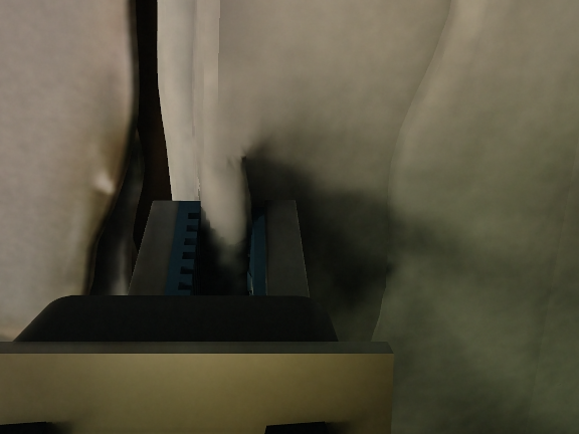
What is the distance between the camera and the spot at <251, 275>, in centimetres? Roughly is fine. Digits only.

12

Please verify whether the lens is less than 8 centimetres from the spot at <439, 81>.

No

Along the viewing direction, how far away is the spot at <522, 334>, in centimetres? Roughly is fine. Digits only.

17

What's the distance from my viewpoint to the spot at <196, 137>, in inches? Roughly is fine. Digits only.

5

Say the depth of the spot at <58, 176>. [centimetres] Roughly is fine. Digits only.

23

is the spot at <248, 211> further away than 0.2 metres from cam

No

